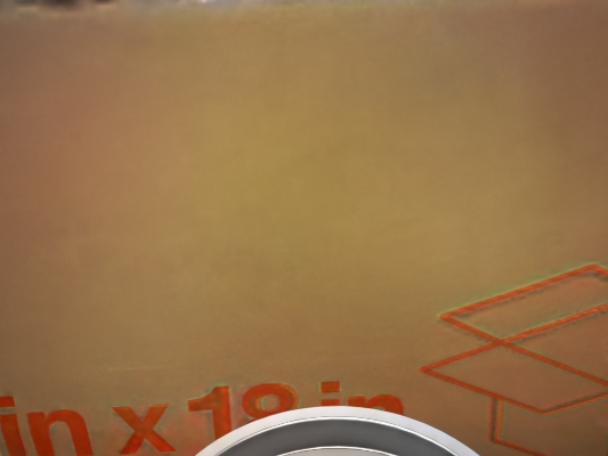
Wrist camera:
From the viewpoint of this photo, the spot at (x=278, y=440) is 14.7cm away.
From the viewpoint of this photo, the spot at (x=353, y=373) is 31.0cm away.
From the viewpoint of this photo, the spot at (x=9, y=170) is 26.9cm away.
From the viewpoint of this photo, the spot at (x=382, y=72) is 25.3cm away.
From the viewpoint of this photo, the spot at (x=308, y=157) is 26.8cm away.
